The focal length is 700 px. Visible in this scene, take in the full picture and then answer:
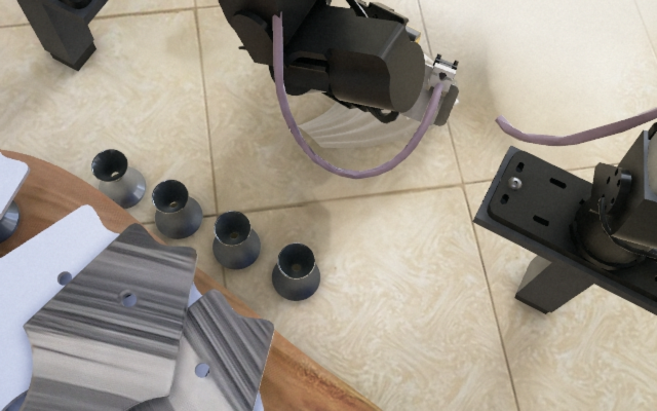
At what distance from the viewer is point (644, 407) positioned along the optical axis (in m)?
0.732

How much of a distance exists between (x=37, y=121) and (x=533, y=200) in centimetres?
57.5

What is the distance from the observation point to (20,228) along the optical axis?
0.662 metres

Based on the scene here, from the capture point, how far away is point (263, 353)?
0.497 meters

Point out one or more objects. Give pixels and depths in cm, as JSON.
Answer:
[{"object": "grey striped panel", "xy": [88, 343], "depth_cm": 48.9}, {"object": "dark hourglass-shaped spool", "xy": [290, 290], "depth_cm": 75.0}, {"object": "grey hourglass-shaped spool", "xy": [114, 160], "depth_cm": 75.3}]

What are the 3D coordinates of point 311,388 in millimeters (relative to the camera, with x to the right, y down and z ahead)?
(-15, 163, 618)

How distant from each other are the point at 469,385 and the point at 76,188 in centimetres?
44.8

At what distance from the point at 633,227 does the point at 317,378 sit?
29.9cm

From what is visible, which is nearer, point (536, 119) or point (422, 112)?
point (422, 112)

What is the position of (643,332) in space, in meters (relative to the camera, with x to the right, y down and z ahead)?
(0.344, 0.139, 0.762)

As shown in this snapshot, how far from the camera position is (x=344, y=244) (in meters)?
0.784

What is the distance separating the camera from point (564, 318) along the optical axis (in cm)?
76.4

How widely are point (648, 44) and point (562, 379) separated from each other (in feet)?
1.508

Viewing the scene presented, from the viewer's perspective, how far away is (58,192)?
67.7cm

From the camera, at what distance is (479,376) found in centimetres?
73.6

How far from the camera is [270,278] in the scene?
2.511 feet

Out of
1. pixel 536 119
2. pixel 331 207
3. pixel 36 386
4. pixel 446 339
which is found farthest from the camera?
pixel 536 119

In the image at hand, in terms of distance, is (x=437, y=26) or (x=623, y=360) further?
(x=437, y=26)
